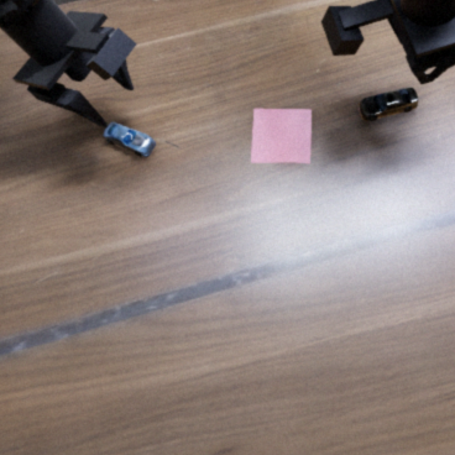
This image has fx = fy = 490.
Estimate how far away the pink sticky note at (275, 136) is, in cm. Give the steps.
Physical span ~ 7.6 cm
Edges: (252, 136), (311, 136)
Span in pixels = 311 - 252 = 59 px
Distance from the camera = focal length * physical span / span in pixels = 490 * 7.6 / 59 = 63.1 cm
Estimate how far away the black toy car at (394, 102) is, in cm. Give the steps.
Physical span ~ 7.5 cm
Edges: (360, 111), (417, 97)
Span in pixels = sqrt((417 - 360)**2 + (111 - 97)**2) = 59 px
Distance from the camera = focal length * physical span / span in pixels = 490 * 7.5 / 59 = 62.3 cm
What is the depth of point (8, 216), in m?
0.617
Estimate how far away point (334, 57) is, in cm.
66.7
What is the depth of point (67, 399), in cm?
53.7
